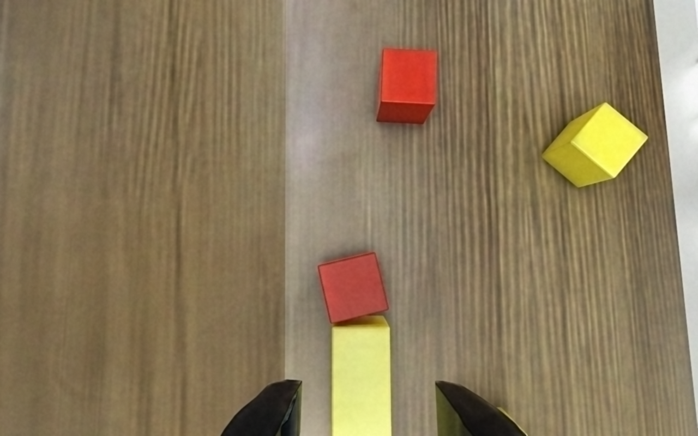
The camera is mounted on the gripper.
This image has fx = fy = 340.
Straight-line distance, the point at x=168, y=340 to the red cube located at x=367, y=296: 117 mm.
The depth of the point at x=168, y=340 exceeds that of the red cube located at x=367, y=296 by 25 mm.
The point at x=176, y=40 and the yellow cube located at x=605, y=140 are 247 mm apart.
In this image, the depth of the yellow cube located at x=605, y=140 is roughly 171 mm.
